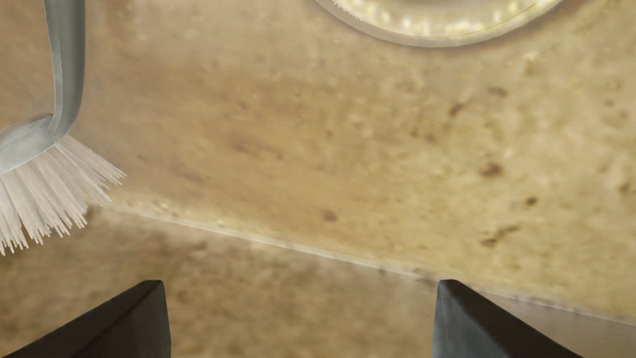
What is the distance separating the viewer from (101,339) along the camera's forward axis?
73 mm

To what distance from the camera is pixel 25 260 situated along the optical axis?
0.284 meters

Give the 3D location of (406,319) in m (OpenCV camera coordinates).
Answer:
(0.035, 0.056, 0.262)

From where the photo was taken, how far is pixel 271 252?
0.288 m

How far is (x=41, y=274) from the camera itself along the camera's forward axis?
0.912 feet

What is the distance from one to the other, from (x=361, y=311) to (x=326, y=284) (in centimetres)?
1.9

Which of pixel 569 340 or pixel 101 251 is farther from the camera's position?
pixel 101 251

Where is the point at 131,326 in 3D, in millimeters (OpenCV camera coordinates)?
(-24, 19, 83)

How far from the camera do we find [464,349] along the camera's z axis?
0.083m

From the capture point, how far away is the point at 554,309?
0.872 ft

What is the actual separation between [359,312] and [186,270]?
0.076 meters

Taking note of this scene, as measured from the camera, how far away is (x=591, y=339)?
25.5cm

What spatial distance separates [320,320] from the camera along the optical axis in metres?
0.261

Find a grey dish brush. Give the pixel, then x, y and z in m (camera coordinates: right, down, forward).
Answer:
(43, 144), at (-0.105, -0.013, 0.250)

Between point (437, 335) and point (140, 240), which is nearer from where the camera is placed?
point (437, 335)

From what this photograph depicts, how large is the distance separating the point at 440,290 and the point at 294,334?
166mm

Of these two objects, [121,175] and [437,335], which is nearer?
[437,335]

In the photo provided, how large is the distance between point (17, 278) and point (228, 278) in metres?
0.089
